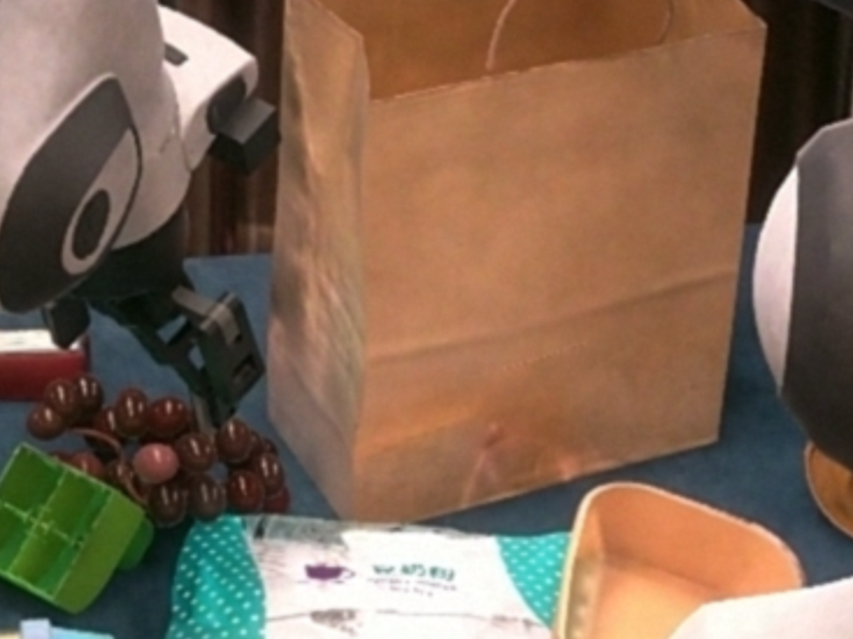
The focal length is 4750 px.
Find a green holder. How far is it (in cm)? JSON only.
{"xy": [49, 528], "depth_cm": 233.4}
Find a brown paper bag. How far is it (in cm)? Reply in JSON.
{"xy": [421, 219], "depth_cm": 231.0}
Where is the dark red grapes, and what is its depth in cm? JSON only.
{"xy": [163, 435], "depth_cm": 238.0}
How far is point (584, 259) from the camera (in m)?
2.351
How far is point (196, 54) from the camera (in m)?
2.182
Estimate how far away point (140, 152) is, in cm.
207.6
